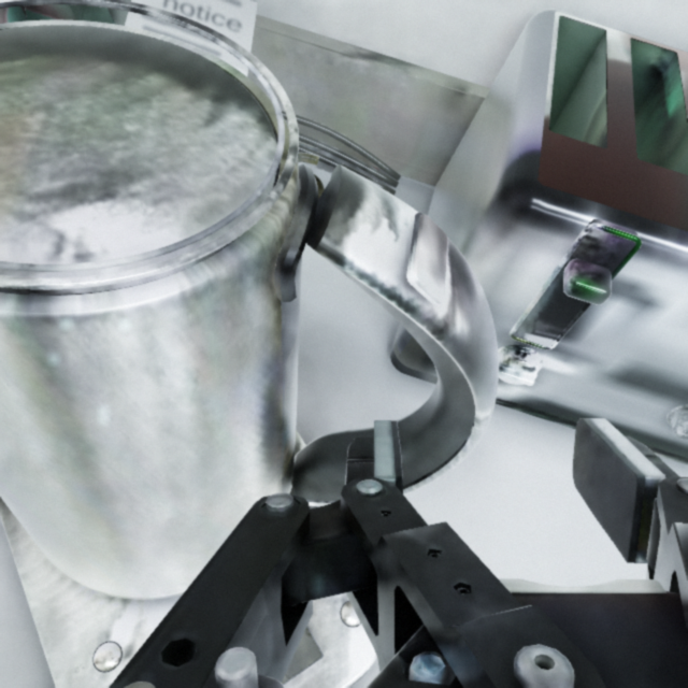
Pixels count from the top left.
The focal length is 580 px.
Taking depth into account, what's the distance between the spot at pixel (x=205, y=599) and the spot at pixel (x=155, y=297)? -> around 0.065 m
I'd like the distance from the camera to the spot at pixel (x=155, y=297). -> around 0.126 m
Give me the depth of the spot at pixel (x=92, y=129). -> around 0.142 m
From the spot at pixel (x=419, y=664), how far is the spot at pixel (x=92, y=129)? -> around 0.136 m
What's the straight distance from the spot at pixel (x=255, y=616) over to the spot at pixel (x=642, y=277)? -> around 0.275 m
